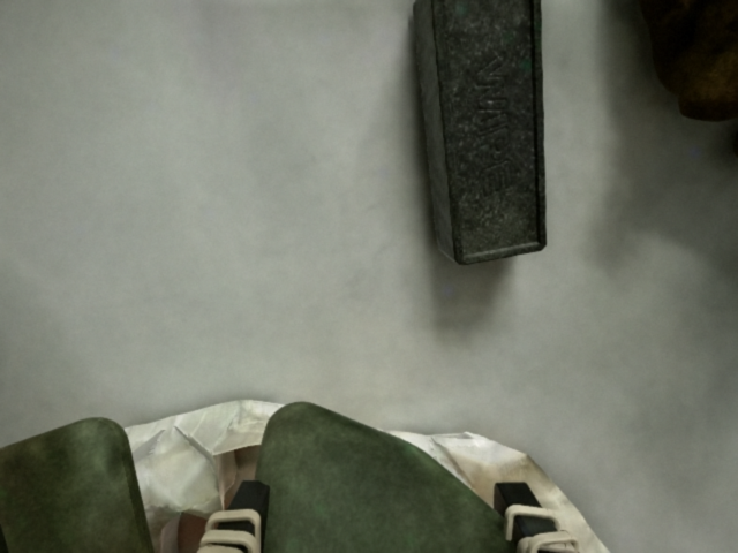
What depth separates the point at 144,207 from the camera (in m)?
0.221

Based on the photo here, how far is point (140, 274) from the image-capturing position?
230 millimetres

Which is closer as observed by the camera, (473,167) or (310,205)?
(473,167)

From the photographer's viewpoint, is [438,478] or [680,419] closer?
[438,478]

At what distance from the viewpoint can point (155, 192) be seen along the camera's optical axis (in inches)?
8.65

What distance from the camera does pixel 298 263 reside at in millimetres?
241

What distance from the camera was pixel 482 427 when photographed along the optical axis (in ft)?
0.957

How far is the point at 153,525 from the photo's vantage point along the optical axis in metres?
0.234

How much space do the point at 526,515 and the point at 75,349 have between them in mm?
240

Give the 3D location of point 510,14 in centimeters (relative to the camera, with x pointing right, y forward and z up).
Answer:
(6.1, 19.2, 11.3)

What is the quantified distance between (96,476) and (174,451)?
0.438 feet

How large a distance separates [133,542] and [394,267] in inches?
6.77

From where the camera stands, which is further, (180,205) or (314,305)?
(314,305)

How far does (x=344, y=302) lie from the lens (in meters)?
0.252

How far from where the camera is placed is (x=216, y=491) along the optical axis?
0.730ft

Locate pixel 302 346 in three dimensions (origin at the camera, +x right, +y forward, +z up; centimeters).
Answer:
(-3.8, 25.6, -4.0)

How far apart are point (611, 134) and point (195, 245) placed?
23.2 cm
